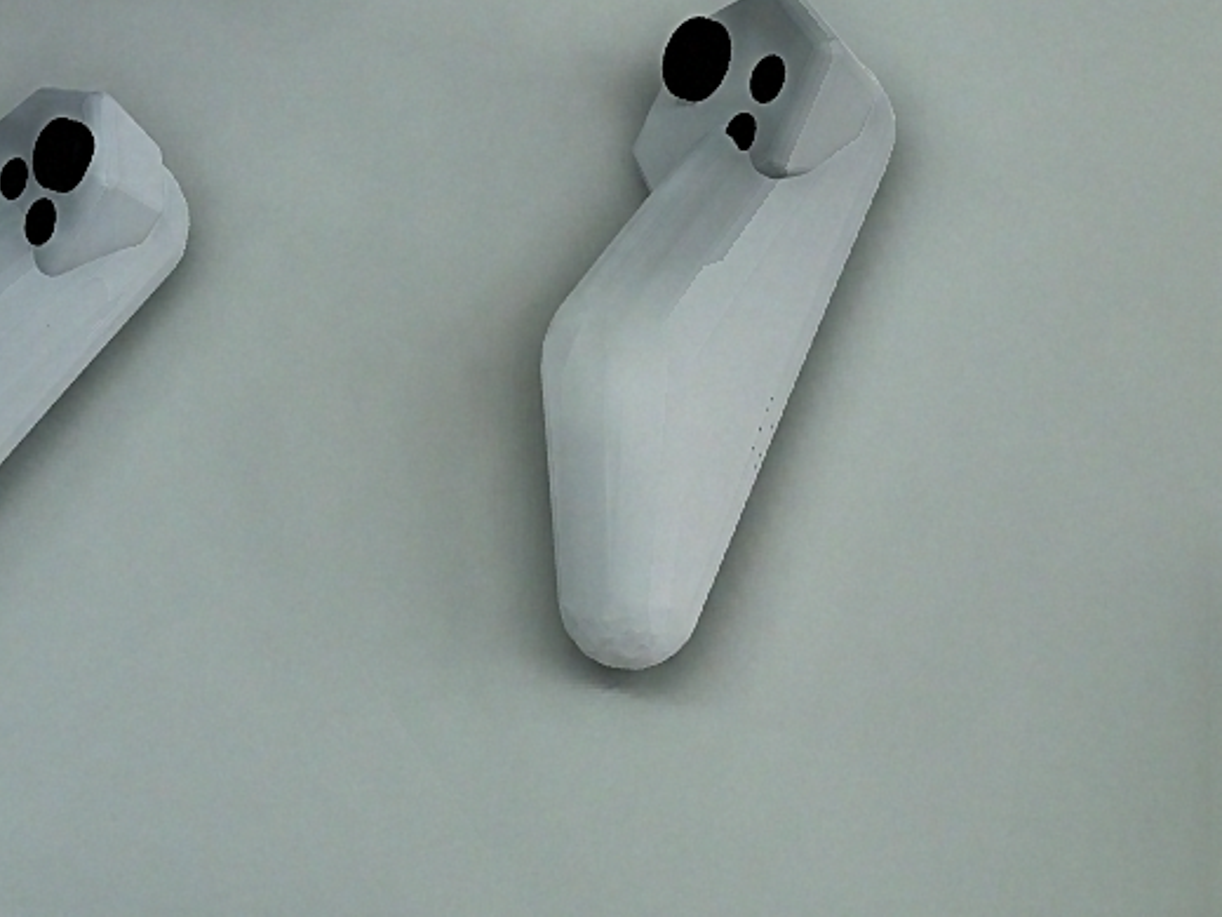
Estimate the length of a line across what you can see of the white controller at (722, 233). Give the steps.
Physical size ≈ 13.0 cm
Endpoints: (562, 620), (816, 9)
Apparent size = √((816 - 562)² + (620 - 9)²) = 662 px
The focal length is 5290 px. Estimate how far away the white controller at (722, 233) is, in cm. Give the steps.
Distance from the camera = focal length × physical size / apparent size = 5290 × 13.0 / 662 = 103.9 cm
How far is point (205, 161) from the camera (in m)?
1.081
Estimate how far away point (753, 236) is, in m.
1.037
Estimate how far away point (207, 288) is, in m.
1.071
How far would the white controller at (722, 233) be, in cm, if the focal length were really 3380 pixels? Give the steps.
Distance from the camera = focal length × physical size / apparent size = 3380 × 13.0 / 662 = 66.4 cm
